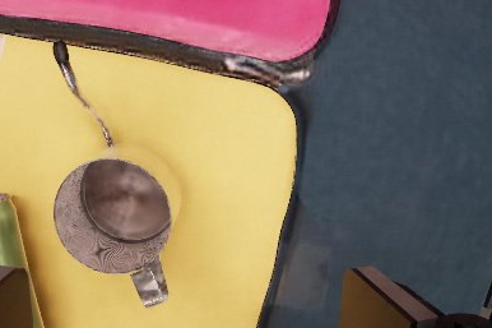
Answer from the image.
Prompt: in my own camera frame should I move up or down so I'm pointing straight at the spot at pixel (154, 91)
Response: Up

Prompt: Should the jaws be shifted right to match up with the steel pitcher located at (91, 220)? Reply YES or NO.
Response: NO

Prompt: fingertips to the spot at pixel (207, 19), full move in tool frame pls
Response: 14 mm to the right; 122 mm up; 184 mm forward

Prompt: left/right distance from the fingertips to the spot at pixel (154, 91)
Response: 23 mm to the left

Prompt: In gripper-forward terms, how far away is the steel pitcher located at (91, 220) from the tips?
Response: 181 mm

